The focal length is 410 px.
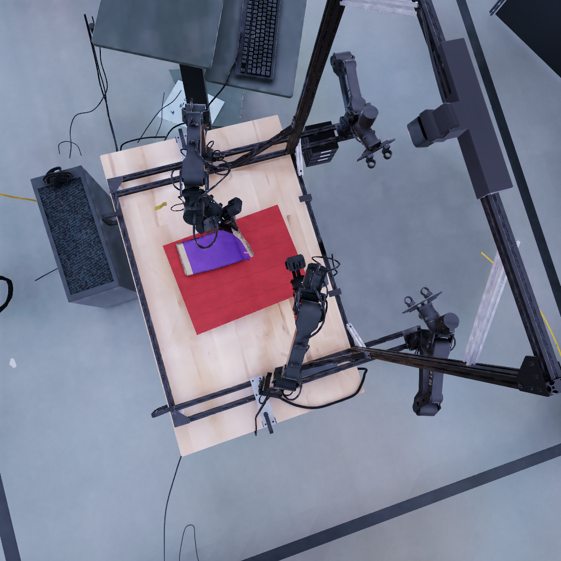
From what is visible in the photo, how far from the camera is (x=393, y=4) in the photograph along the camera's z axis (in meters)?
0.723

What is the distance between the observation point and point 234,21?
1.713 meters

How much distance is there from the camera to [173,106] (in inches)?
96.14

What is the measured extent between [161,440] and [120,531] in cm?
51.0

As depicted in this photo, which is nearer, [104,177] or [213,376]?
[213,376]

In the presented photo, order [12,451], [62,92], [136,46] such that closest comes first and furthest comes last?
[136,46] < [12,451] < [62,92]

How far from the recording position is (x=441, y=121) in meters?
0.629

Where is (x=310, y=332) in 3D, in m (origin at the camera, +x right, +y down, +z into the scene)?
(0.080, 0.139, 1.099)

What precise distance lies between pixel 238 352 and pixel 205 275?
32.7 cm

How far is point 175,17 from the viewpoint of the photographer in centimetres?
159.0

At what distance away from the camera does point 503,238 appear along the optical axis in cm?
62.4

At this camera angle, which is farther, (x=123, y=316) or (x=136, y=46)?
(x=123, y=316)

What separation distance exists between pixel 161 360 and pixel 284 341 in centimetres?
47.6

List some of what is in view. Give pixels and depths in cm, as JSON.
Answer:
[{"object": "board", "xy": [239, 282], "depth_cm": 156.3}]

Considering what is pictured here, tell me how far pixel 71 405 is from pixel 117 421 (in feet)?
0.873

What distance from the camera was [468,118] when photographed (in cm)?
62.8

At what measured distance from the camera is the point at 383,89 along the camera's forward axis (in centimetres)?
273.2

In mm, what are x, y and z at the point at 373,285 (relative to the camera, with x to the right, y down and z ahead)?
(585, 29, 2567)
